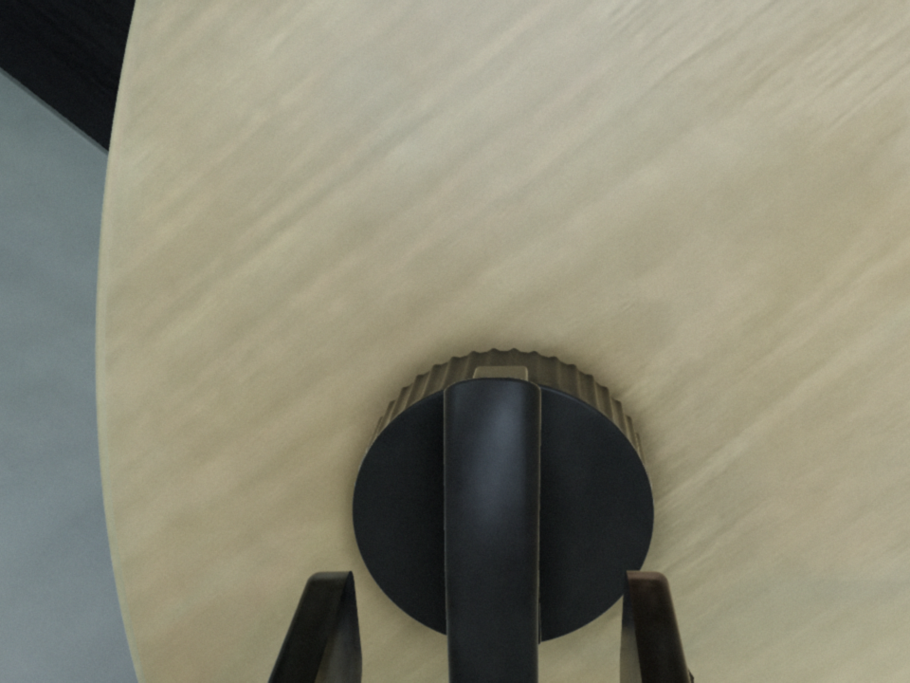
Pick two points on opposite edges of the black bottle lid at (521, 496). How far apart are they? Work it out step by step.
Physical span ≈ 7.0 cm
Endpoints: (386, 595), (630, 417)
Apparent span = sqrt((630 - 386)^2 + (595 - 417)^2) = 302 px
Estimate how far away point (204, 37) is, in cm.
17.0
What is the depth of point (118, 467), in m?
0.200
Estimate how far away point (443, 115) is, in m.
0.174
